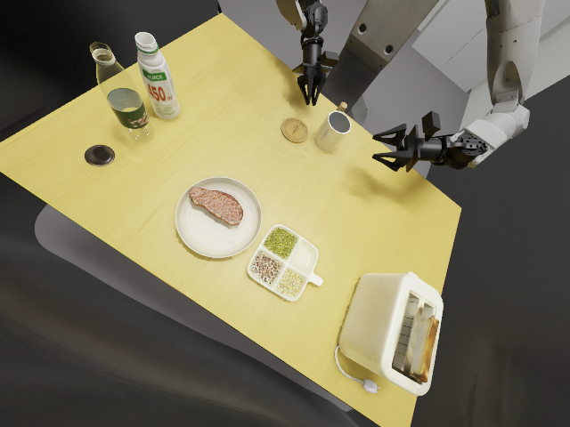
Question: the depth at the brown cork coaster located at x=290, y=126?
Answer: 0.705 m.

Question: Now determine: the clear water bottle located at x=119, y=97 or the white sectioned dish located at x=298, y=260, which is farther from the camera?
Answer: The white sectioned dish.

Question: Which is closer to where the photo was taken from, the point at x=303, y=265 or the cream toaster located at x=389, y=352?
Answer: The cream toaster located at x=389, y=352.

